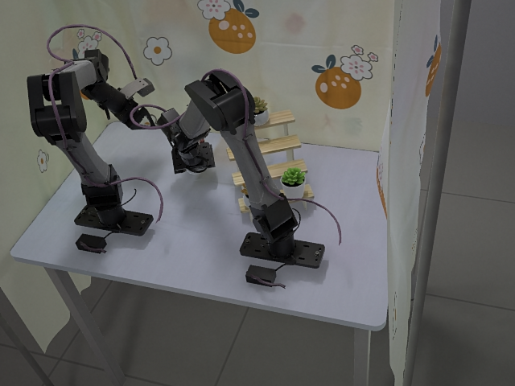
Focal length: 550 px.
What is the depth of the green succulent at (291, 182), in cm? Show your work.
Physical size ~ 6.2 cm
Edge pixels: (281, 182), (304, 182)
Size in pixels = 304 - 281 = 23 px
Depth = focal length * physical size / size in pixels = 550 * 6.2 / 23 = 148.3 cm
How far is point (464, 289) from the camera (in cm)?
216.8
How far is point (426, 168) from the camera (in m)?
2.711
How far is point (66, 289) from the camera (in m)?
1.555
